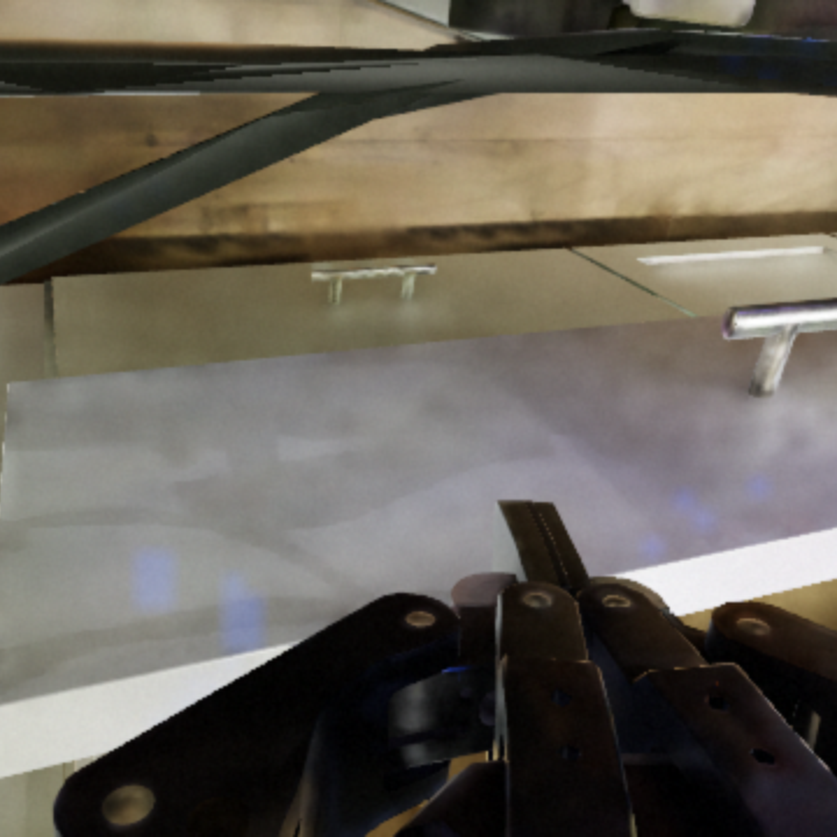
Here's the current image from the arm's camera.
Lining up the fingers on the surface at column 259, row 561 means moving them 5.8 centimetres left and 2.0 centimetres down.
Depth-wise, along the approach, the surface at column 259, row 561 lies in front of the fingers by 3.2 centimetres.
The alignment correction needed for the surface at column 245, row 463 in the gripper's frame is 6.8 centimetres left and 1.1 centimetres down.
